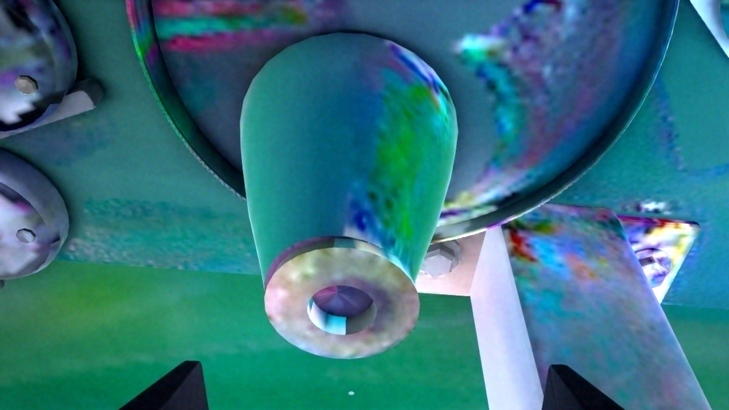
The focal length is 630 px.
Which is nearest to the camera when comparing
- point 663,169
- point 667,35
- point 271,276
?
point 271,276

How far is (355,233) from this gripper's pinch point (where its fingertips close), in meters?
0.029

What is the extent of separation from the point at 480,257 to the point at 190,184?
106 millimetres

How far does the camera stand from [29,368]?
279mm

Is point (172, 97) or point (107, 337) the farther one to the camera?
point (107, 337)

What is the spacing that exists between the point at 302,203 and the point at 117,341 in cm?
17.6

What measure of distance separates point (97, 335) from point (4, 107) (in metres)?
0.117

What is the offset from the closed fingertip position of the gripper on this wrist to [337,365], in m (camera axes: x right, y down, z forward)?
(-0.014, 0.036, 0.161)

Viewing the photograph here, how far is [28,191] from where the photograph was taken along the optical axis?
0.672 ft

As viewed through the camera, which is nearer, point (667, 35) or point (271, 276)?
point (271, 276)

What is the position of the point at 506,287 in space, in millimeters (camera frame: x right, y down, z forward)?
(43, 25, 193)

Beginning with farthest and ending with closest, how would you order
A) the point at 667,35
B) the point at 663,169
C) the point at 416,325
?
the point at 416,325 > the point at 663,169 > the point at 667,35

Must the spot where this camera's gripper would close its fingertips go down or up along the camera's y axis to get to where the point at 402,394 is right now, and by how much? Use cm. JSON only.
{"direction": "down", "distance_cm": 5.3}

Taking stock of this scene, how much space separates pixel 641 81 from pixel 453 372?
15.4cm

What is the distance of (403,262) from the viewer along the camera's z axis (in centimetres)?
12.7

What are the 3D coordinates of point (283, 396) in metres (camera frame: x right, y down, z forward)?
(-0.037, 0.088, 0.289)

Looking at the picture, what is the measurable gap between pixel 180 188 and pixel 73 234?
48 millimetres

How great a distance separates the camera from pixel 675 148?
0.675 feet

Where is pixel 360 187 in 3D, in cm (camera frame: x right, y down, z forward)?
(-0.1, -0.4, 13.0)

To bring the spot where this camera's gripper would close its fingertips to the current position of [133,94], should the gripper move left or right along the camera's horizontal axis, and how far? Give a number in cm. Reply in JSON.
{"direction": "left", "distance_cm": 7.3}

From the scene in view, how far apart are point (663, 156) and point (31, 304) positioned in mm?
243

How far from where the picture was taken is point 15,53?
0.172 meters

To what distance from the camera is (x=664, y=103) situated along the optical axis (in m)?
0.196

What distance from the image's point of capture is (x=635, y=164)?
210 millimetres

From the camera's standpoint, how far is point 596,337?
171 mm

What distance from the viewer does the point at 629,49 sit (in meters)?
0.168
